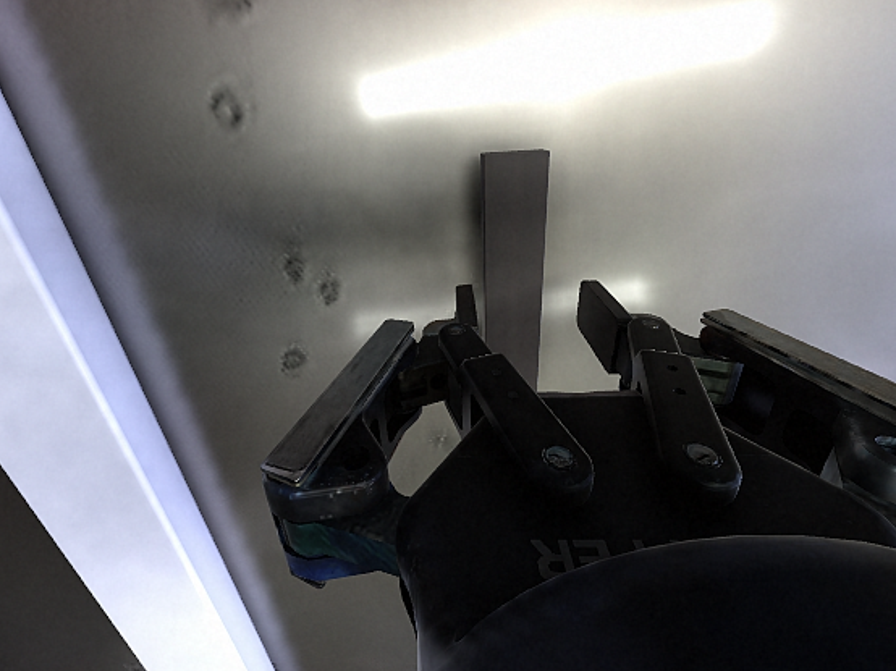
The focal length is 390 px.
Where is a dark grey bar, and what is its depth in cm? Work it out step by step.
Location: (511, 227)
Edges: (482, 270), (543, 270)
Size in the image = 543 − 482 = 61 px
Physical size ≈ 2.6 cm
Depth = focal length × physical size ÷ size in the image = 390 × 2.6 ÷ 61 = 16.6 cm
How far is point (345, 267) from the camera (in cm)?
18.5
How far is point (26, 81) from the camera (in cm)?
15.7
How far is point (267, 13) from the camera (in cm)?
14.6
